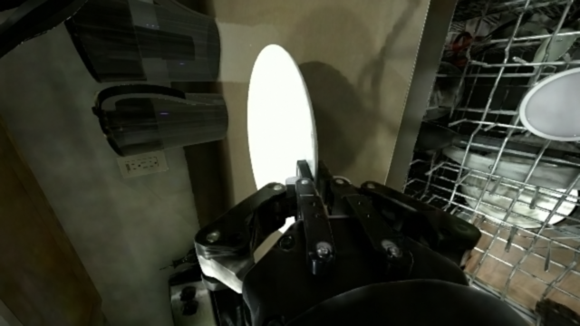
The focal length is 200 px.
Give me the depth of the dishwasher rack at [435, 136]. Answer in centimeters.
~38.4 centimeters.
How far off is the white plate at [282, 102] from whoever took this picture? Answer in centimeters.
~20.3 centimeters.
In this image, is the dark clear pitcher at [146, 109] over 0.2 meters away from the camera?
Yes.
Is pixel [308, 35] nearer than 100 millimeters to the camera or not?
No.
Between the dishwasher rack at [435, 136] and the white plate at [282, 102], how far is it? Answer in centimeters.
~34.5 centimeters.
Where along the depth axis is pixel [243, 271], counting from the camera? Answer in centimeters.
~7.6 centimeters.
